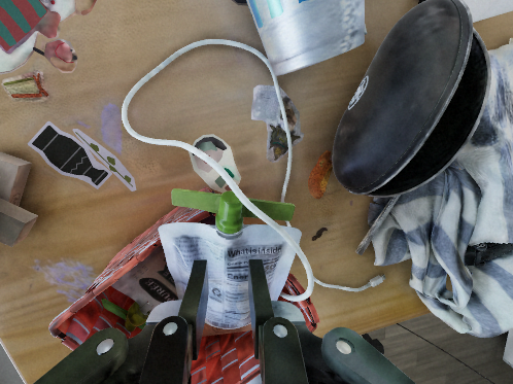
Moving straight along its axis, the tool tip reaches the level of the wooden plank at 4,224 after 5.4 cm.
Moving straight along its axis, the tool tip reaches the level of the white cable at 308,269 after 1.2 cm.
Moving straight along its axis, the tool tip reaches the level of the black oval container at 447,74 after 4.4 cm.
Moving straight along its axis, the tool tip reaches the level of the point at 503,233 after 8.9 cm.
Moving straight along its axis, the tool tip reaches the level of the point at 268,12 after 5.7 cm.
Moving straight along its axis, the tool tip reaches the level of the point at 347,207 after 12.8 cm.
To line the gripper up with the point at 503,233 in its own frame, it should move 26.2 cm to the right and 2.1 cm down.
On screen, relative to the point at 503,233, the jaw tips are lower.
